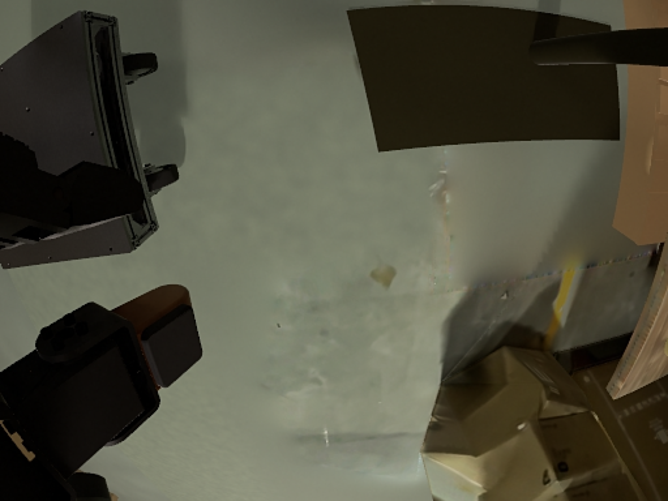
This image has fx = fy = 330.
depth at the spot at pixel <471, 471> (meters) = 1.005
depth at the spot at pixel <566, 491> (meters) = 0.567
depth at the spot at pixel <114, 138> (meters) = 0.632
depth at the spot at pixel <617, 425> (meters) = 0.842
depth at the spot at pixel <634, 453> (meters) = 0.711
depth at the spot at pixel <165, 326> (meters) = 0.087
